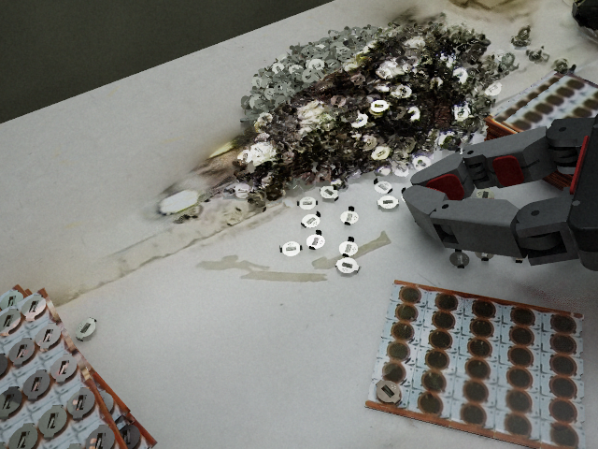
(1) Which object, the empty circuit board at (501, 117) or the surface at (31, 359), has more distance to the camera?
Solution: empty circuit board at (501, 117)
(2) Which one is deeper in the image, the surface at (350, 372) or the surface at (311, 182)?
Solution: surface at (311, 182)
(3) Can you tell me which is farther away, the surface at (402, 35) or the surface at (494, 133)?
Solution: surface at (402, 35)
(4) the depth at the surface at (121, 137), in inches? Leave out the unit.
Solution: 25.8
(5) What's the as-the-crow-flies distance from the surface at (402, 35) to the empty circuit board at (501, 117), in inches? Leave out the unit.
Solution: 7.9
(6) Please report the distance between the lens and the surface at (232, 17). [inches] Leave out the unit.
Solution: 70.3
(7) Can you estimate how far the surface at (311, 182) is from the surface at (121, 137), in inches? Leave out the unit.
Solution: 9.6
